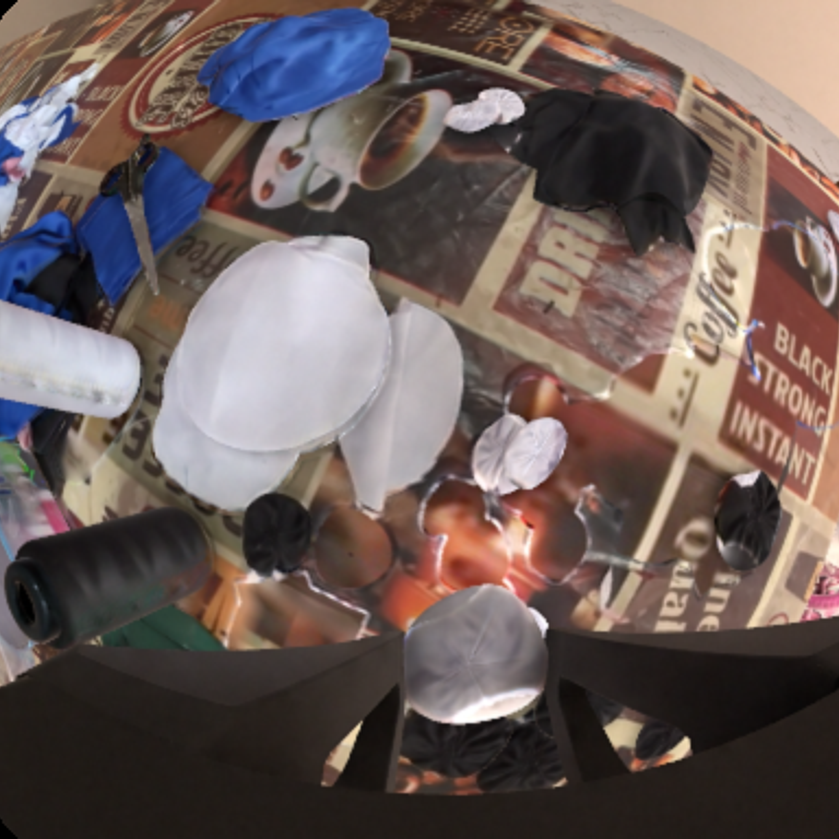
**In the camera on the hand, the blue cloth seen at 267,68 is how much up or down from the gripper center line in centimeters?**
up by 30.1 centimeters

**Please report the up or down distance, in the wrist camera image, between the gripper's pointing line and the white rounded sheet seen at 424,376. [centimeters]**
up by 8.1 centimeters

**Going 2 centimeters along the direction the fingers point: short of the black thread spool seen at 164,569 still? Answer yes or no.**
yes

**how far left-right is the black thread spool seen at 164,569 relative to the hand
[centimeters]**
left by 12.5 centimeters

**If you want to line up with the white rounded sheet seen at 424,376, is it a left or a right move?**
left

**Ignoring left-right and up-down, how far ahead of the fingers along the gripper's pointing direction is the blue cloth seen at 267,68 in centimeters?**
8.8 centimeters

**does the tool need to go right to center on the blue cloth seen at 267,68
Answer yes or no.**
no

